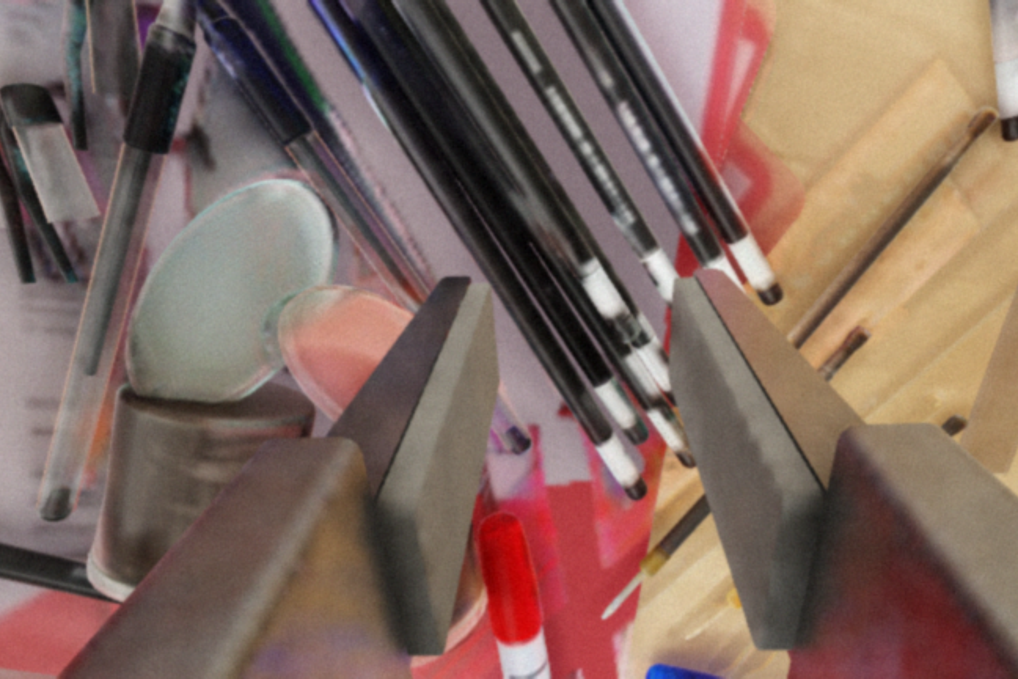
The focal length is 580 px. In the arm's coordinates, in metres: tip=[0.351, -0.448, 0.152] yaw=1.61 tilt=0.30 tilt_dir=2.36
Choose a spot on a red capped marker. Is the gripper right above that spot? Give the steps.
Red capped marker: pixel (534, 656)
Where the gripper would land: (521, 277)
Error right in the image ≈ -0.002 m
Error up in the image ≈ -0.113 m
Image right, in the arm's axes = (cos(yaw), sin(yaw)) = (cos(1.61), sin(1.61)) = (-0.039, 0.999)
Image up, in the arm's axes = (-sin(yaw), cos(yaw)) = (-0.999, -0.039)
Move = error right × image right + error up × image up = -0.002 × (-0.039, 0.999) + (-0.113) × (-0.999, -0.039) = (0.113, 0.002) m
Target = tip + move = (0.351, -0.448) + (0.113, 0.002) = (0.464, -0.446) m
Length of the move = √(0.113² + 0.002²) = 0.113 m
Lined up (within 0.02 m)? 0.113 ≥ 0.02, so no
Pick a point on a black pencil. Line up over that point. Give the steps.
Black pencil: pixel (772, 291)
Where the gripper would land: (521, 277)
Error right in the image ≈ 0.075 m
Error up in the image ≈ -0.009 m
Image right, in the arm's axes = (cos(yaw), sin(yaw)) = (cos(1.61), sin(1.61)) = (-0.039, 0.999)
Image up, in the arm's axes = (-sin(yaw), cos(yaw)) = (-0.999, -0.039)
Move = error right × image right + error up × image up = 0.075 × (-0.039, 0.999) + (-0.009) × (-0.999, -0.039) = (0.006, 0.075) m
Target = tip + move = (0.351, -0.448) + (0.006, 0.075) = (0.357, -0.373) m
Length of the move = √(0.006² + 0.075²) = 0.075 m
Already lined up (within 0.02 m)? 0.075 ≥ 0.02, so no
